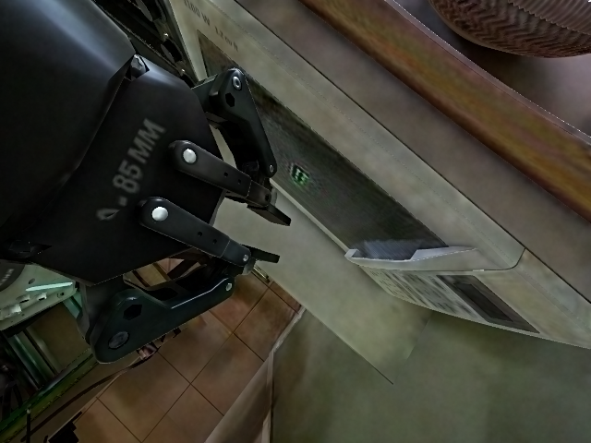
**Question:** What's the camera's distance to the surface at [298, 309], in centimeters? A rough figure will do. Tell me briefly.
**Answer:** Looking through the camera, the surface at [298, 309] is about 127 cm away.

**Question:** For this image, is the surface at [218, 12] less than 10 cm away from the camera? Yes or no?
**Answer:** no

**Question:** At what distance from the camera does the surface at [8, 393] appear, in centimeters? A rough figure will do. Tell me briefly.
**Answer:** From the viewpoint of this photo, the surface at [8, 393] is 37 cm away.

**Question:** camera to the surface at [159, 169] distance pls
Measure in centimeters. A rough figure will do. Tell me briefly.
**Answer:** Seen from the camera, the surface at [159, 169] lies at a depth of 7 cm.

